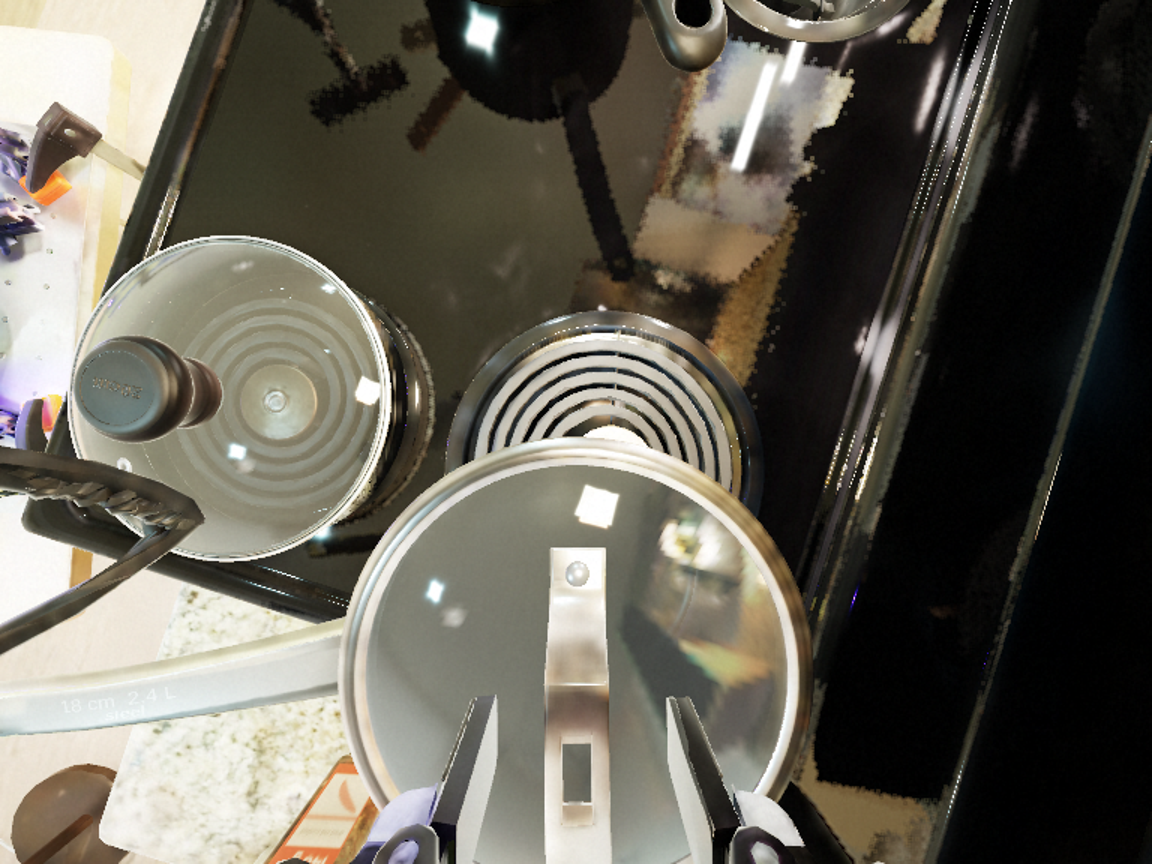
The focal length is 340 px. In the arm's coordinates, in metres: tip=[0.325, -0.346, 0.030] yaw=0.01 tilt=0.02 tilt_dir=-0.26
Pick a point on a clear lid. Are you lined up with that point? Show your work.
Clear lid: at (275, 396)
Where the gripper would land: (579, 705)
Error right in the picture: about -0.174 m
Error up in the picture: about 0.116 m
Picture right, in the arm's axes = (cos(yaw), sin(yaw)) = (cos(0.01), sin(0.01)) = (1.000, 0.010)
Picture up, in the arm's axes = (-sin(yaw), cos(yaw)) = (-0.010, 1.000)
Move = error right * picture right + error up * picture up = -0.174 * (1.000, 0.010) + 0.116 * (-0.010, 1.000) = (-0.175, 0.114) m
Target = tip + move = (0.325, -0.346) + (-0.175, 0.114) = (0.150, -0.232) m
Distance to move = sqrt((-0.175)^2 + 0.114^2) = 0.209 m
Lined up (within 0.02 m)? 0.209 >= 0.02, so no
